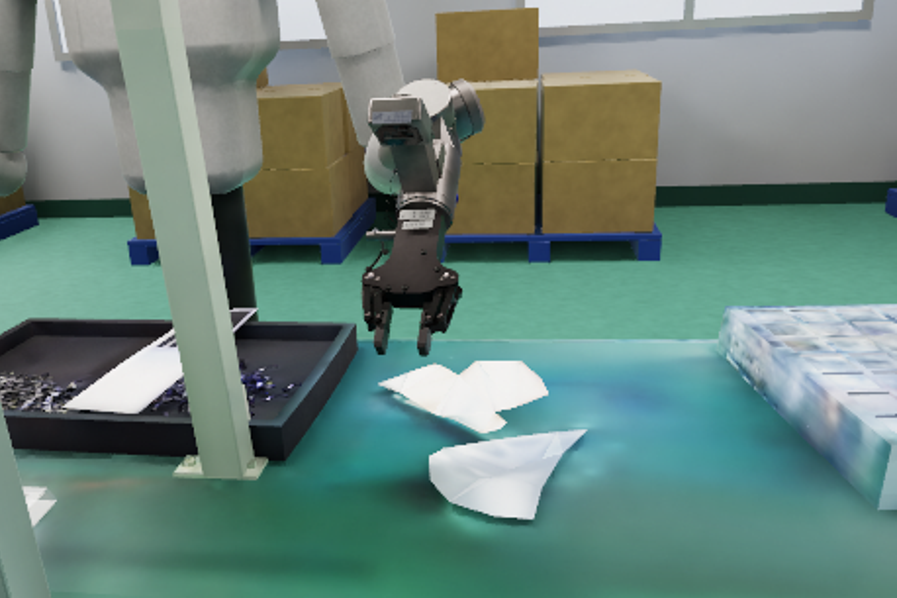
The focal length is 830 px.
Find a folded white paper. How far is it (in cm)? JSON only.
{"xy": [484, 479], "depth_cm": 74.5}
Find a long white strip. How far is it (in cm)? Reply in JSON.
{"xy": [157, 359], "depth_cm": 97.2}
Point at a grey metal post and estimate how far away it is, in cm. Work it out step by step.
Pixel: (185, 240)
Edge pixels: (163, 27), (221, 478)
Size in the image = sqrt((221 - 163)^2 + (478 - 27)^2) = 455 px
Actual size: about 39.5 cm
Depth = focal length * actual size / size in the image = 830 * 39.5 / 455 = 72.1 cm
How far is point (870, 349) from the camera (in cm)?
85.6
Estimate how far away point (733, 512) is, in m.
0.688
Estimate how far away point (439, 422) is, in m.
0.873
